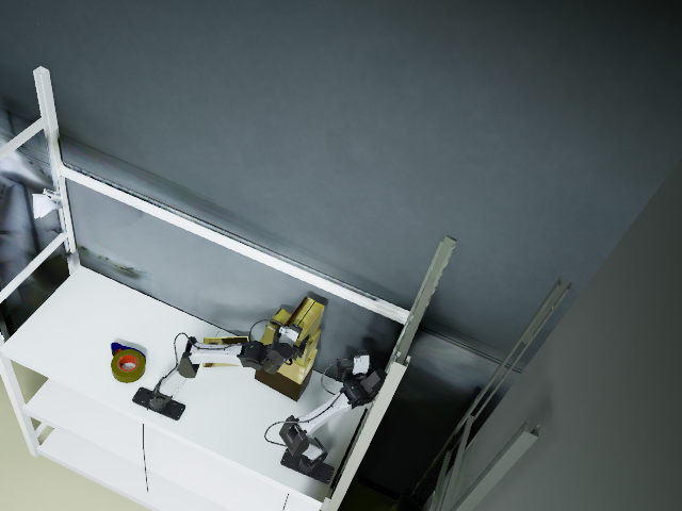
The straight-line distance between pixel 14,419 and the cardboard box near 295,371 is 6.0 feet.
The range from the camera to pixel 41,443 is 11.0 feet.
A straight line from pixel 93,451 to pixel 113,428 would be 1.5 feet long.
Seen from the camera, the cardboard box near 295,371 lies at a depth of 8.2 feet.
